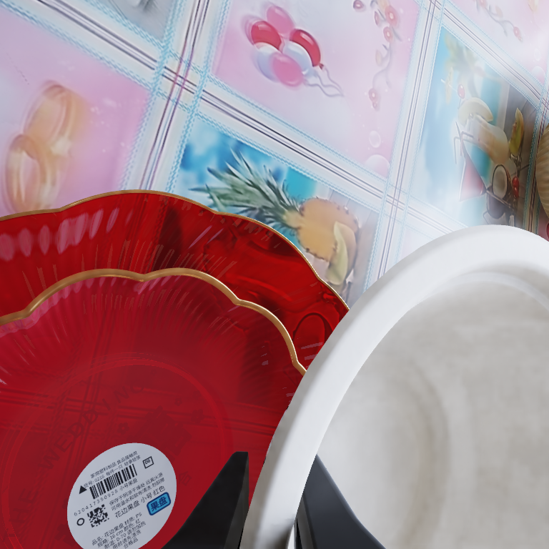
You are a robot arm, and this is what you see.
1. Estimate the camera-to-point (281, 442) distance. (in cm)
I'd say 7.1 centimeters.
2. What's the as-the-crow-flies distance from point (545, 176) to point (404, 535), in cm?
Roughly 32.3 centimeters in a straight line.
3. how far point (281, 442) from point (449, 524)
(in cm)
I'd say 11.2 centimeters.
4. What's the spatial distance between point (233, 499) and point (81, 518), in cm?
It comes to 14.0 centimeters.
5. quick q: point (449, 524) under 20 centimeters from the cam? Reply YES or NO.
YES
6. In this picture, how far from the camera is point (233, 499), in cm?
8.2 centimeters from the camera.
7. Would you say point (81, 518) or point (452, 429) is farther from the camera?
I think point (81, 518).
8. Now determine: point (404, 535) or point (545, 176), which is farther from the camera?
Point (545, 176) sits farther back.
